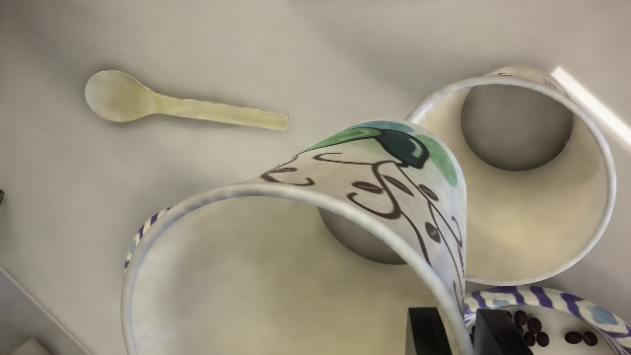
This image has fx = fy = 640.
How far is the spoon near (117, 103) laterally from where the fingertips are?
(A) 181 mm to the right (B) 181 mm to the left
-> B
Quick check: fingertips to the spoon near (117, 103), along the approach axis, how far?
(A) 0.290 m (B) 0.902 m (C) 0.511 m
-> A
